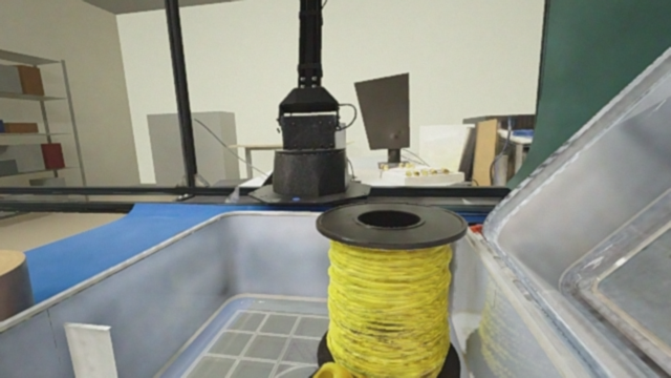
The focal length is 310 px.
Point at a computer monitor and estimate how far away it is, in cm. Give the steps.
Position in the image: (377, 100)
Edge pixels: (364, 127), (409, 118)
Apparent size = sqrt((409 - 364)^2 + (127 - 118)^2) = 46 px
True size ≈ 18.7 cm
Distance from the camera = focal length * true size / apparent size = 310 * 18.7 / 46 = 126.0 cm
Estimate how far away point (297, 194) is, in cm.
49.3
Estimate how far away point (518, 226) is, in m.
0.21
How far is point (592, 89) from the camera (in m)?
0.42
